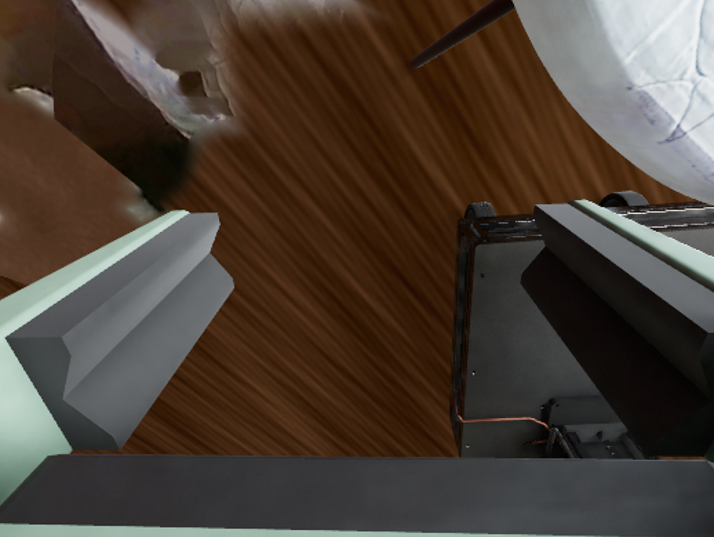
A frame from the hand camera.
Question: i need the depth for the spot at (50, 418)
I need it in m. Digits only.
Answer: 0.051

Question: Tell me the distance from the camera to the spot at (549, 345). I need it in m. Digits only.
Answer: 0.701

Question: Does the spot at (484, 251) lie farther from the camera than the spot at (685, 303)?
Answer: yes

